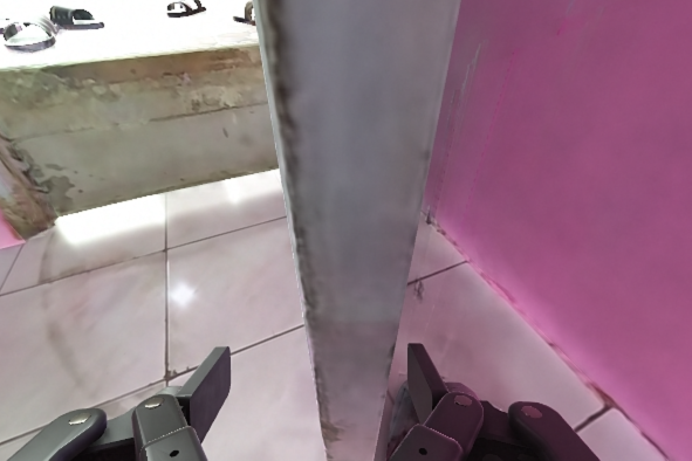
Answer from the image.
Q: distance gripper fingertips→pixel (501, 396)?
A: 44.2 centimetres.
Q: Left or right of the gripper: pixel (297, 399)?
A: Left.
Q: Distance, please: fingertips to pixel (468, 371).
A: 43.4 centimetres.
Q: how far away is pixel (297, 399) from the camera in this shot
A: 46.0 centimetres.
